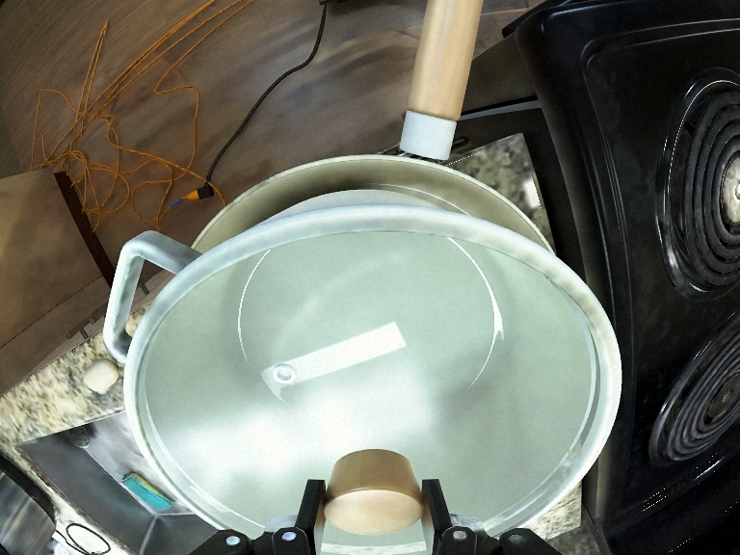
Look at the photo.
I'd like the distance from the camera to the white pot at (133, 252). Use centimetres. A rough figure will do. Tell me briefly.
The white pot at (133, 252) sits about 14 cm away.

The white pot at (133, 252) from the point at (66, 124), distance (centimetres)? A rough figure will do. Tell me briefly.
Around 143 cm.

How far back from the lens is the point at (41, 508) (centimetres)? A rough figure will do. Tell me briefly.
The camera is 40 cm from the point at (41, 508).

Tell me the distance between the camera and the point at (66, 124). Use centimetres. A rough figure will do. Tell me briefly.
It's roughly 93 cm from the lens.

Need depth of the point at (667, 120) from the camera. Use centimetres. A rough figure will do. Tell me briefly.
I'd estimate 16 cm.

